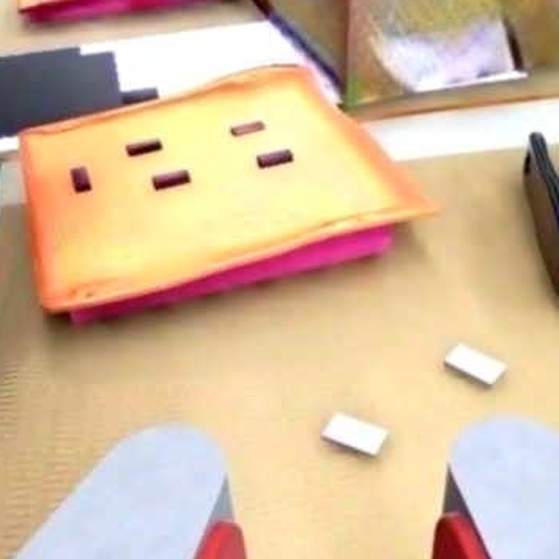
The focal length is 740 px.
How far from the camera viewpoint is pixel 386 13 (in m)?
0.39

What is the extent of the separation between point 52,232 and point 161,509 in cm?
21.8

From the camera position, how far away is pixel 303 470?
0.22 metres

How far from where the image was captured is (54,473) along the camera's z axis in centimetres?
22.9

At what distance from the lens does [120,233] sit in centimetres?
29.6

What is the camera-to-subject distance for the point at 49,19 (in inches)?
20.99

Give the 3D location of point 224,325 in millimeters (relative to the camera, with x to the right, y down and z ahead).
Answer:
(-20, 17, 278)

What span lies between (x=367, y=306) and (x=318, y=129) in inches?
4.29

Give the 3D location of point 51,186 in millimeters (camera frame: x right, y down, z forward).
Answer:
(-97, -39, 328)

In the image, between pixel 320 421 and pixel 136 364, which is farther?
pixel 136 364

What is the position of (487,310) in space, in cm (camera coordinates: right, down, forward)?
(7.8, 1.2, 27.4)

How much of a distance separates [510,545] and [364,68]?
1.111 feet

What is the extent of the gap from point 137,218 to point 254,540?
14.8cm

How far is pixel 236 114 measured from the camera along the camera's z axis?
0.37m

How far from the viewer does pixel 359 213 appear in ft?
0.96

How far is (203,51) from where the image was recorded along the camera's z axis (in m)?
0.48

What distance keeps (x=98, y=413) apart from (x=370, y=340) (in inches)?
3.84

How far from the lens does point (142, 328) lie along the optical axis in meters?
0.28

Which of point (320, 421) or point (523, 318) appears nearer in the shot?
point (320, 421)

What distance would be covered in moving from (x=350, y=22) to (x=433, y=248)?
14.0 cm
